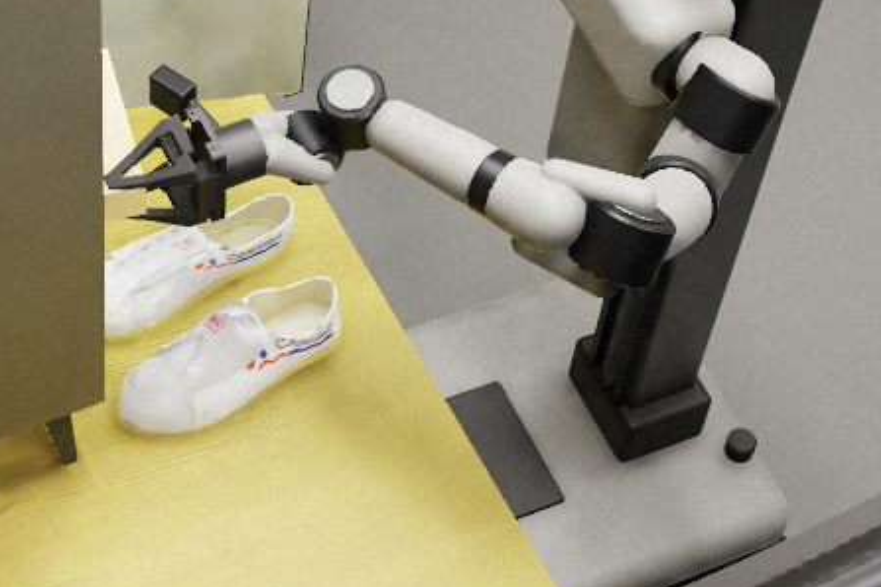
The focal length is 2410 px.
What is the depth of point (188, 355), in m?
2.445
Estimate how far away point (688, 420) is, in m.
3.163
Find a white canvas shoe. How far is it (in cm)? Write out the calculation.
Pixel: (300, 324)
Edge pixels: (128, 428), (336, 288)
Apparent span = √((336 - 128)² + (428 - 288)²) = 251 px
True span ≈ 26.2 cm
Distance from the camera = focal length · true span / apparent span = 2410 · 26.2 / 251 = 251.6 cm
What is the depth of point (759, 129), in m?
2.412
